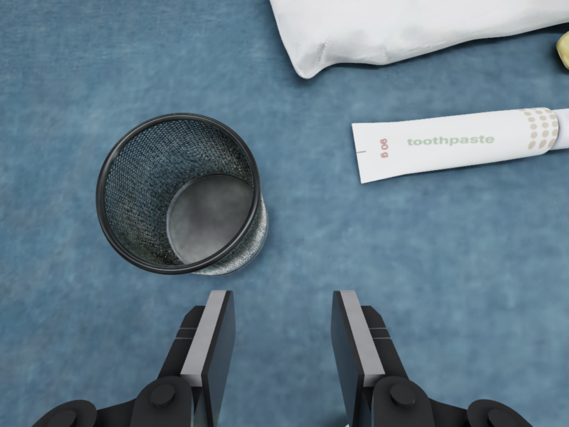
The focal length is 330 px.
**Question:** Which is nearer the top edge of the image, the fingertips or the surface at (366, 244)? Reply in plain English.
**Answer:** The surface at (366, 244) is nearer the top of the image than the fingertips.

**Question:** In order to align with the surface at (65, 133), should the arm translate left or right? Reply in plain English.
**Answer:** Relative to my fingers, the surface at (65, 133) is on my left.

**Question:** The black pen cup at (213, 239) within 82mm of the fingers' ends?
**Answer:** no

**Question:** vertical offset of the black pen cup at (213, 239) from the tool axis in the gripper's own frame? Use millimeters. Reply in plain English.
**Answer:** The up/down offset of the black pen cup at (213, 239) from the tool axis, in the gripper's frame, is 42mm down.

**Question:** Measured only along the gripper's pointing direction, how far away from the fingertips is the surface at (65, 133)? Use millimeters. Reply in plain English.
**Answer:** Counting only the direction the gripper points, the surface at (65, 133) is ahead of the jaw tips by 205mm.

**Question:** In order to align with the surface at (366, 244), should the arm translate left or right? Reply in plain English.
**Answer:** In the photo, the surface at (366, 244) is found to the right of the gripper.

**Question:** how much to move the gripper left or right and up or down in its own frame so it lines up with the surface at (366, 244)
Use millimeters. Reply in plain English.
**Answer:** The alignment correction needed for the surface at (366, 244) in the end effector's frame is 66mm right and 47mm down.

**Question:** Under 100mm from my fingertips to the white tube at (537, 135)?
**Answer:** no

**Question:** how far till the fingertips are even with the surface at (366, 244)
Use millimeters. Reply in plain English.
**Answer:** Moving straight along its axis, the tool tip reaches the level of the surface at (366, 244) after 147mm.

